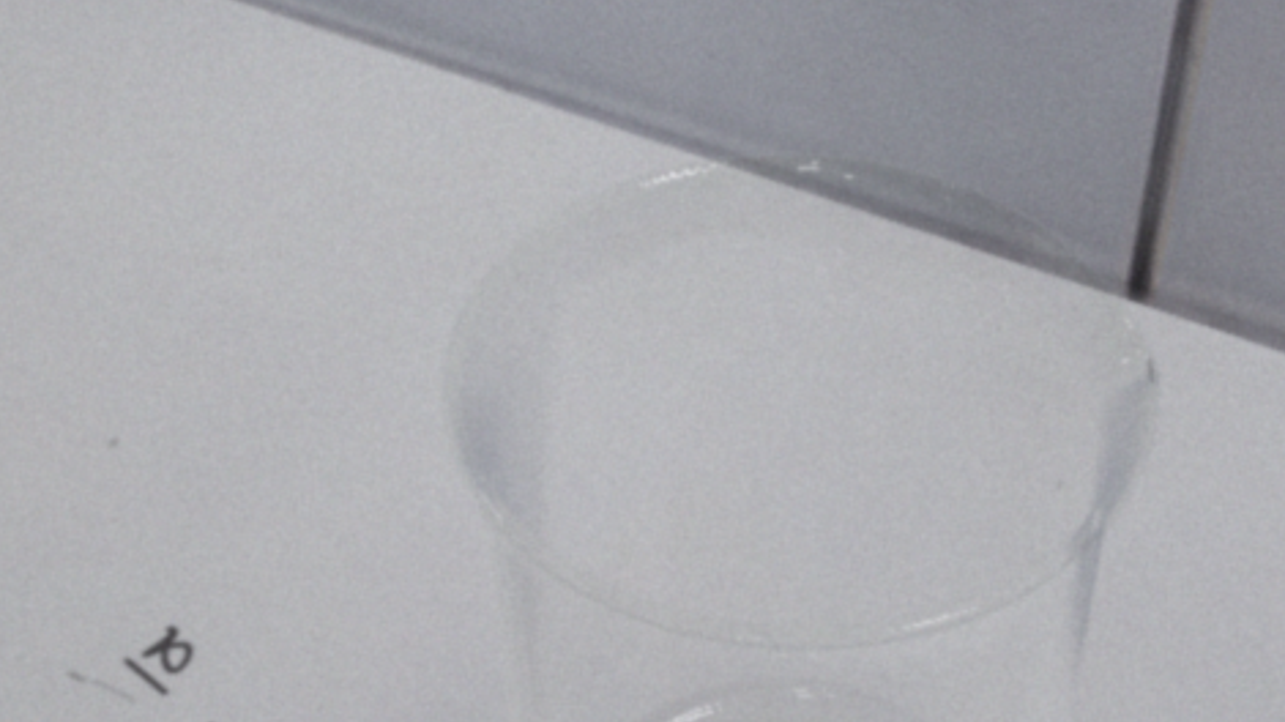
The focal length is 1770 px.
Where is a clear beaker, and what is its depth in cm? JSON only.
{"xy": [857, 400], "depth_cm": 24.7}
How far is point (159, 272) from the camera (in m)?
0.375
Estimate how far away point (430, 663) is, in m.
0.293
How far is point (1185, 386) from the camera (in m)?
0.349
